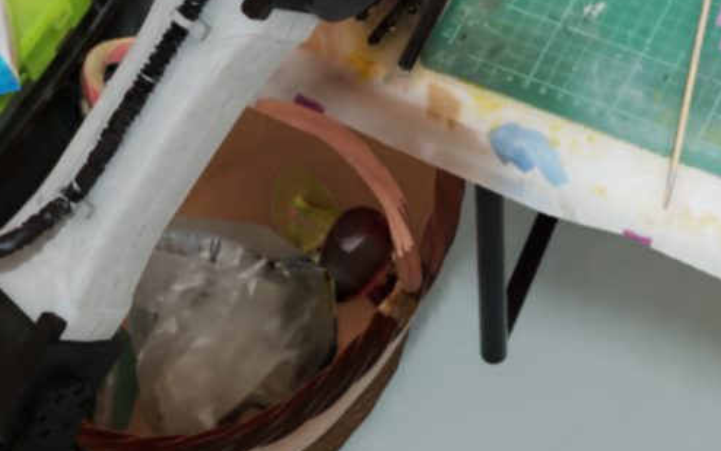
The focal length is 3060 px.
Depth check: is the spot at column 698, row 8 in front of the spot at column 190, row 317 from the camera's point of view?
Yep
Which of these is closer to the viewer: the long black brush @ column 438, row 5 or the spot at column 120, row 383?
The long black brush @ column 438, row 5
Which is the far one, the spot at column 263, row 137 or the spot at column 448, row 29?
The spot at column 263, row 137
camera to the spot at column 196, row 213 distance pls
248 centimeters
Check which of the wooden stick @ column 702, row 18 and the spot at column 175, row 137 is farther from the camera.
The wooden stick @ column 702, row 18
